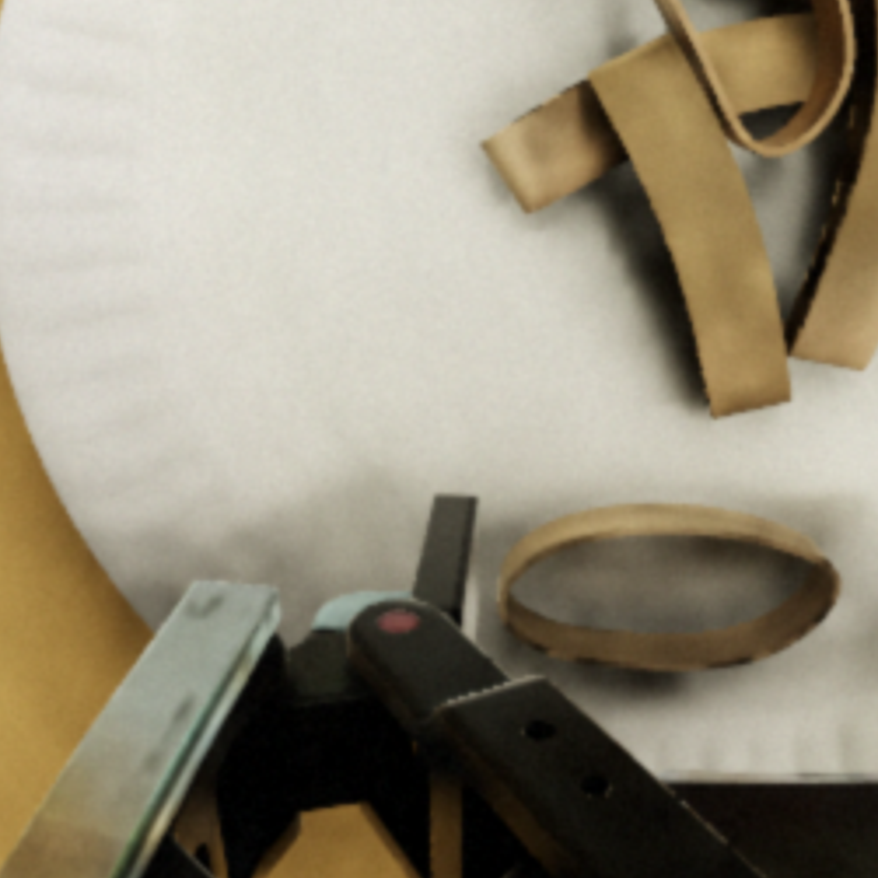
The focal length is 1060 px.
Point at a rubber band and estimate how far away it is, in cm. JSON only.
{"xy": [512, 617], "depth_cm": 17.0}
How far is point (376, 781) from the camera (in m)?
0.12
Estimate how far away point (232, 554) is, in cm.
16.7
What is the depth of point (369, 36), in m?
0.14
